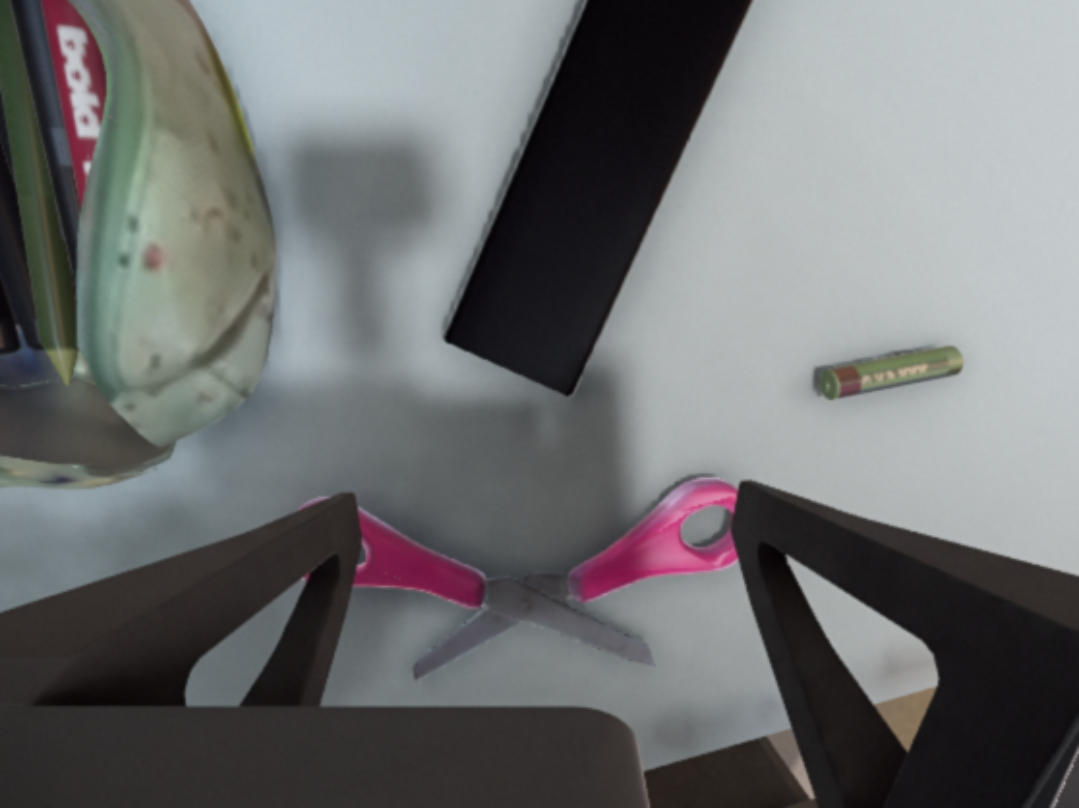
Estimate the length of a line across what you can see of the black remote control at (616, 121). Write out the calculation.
Actual size ≈ 4.4 cm
Edge pixels: (547, 91), (684, 152)
Apparent size = √((684 − 547)² + (152 − 91)²) = 150 px
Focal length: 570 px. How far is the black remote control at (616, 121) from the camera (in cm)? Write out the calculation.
Depth = focal length × actual size ÷ apparent size = 570 × 4.4 ÷ 150 = 16.7 cm
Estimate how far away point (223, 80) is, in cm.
15.3
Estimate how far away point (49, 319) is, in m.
0.149
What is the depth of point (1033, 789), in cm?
5.6
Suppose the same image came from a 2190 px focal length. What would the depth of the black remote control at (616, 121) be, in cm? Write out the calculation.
Depth = focal length × actual size ÷ apparent size = 2190 × 4.4 ÷ 150 = 64.2 cm
